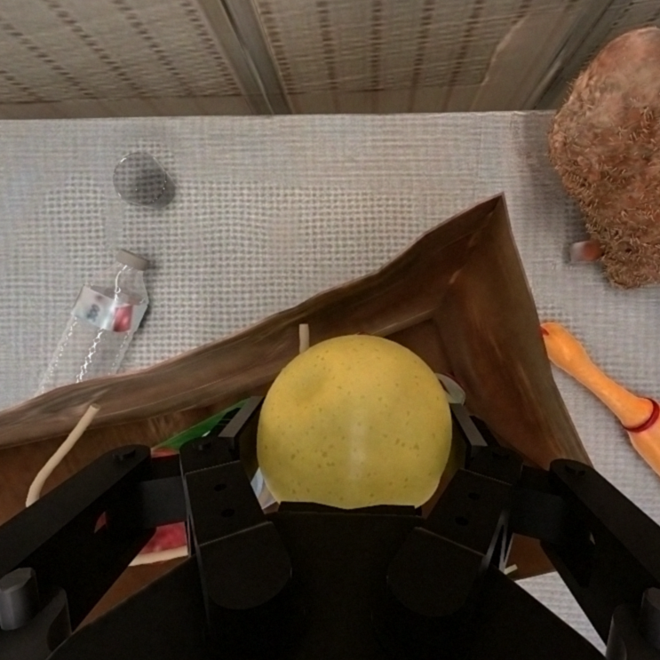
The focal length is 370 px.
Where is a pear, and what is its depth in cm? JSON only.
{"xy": [331, 444], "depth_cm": 10.8}
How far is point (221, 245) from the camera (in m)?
0.418
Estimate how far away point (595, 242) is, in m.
0.373
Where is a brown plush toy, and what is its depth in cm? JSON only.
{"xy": [631, 169], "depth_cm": 28.7}
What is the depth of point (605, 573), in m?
0.077
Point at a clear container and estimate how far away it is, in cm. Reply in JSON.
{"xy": [129, 178], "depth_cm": 40.7}
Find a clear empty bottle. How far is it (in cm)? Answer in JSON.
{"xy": [105, 308], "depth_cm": 36.7}
